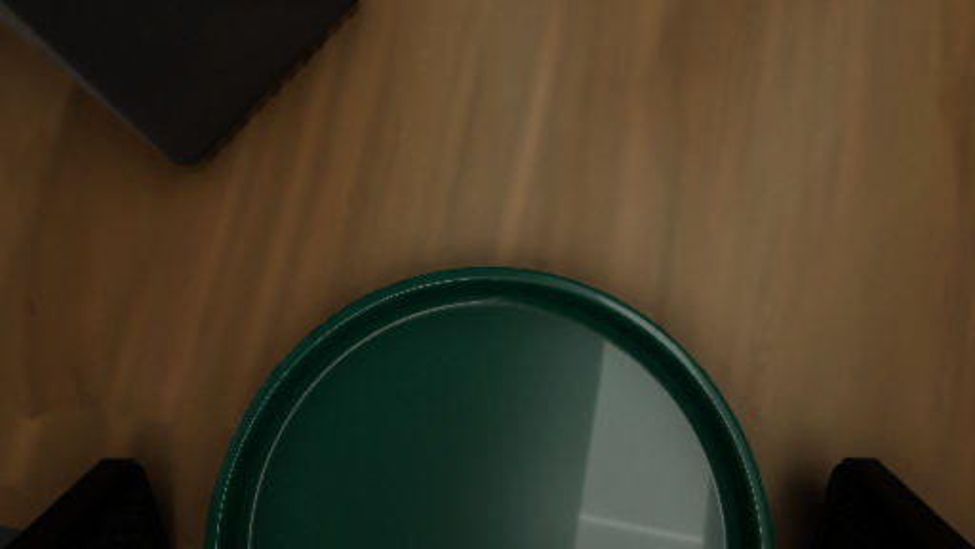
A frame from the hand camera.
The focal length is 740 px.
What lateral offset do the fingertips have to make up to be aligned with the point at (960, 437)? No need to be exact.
8 cm right
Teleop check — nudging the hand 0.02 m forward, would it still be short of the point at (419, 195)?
yes
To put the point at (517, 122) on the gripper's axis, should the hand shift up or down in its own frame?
up
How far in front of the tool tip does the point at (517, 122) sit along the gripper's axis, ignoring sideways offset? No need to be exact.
5 cm
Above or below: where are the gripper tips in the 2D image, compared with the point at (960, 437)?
below
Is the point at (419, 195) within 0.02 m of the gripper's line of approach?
no
